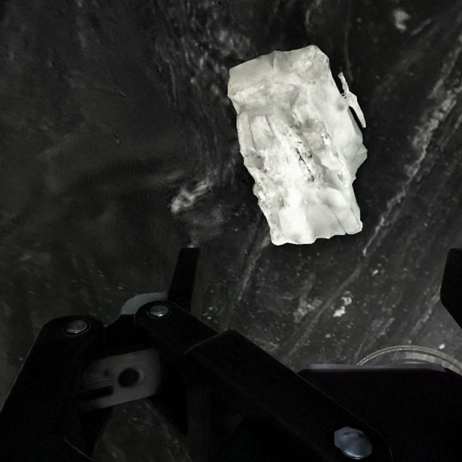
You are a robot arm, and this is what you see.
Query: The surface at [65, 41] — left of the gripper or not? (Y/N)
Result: Y.
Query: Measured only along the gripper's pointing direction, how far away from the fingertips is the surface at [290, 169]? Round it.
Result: 8 centimeters in the pointing direction.
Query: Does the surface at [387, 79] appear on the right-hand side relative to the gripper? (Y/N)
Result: Y.
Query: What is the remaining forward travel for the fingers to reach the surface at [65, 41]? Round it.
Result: I'd say 20 centimeters.
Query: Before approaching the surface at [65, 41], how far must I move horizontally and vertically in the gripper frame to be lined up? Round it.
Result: The gripper should go 15 centimeters to the left and 7 centimeters up.
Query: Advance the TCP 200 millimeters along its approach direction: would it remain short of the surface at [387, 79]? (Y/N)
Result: N.
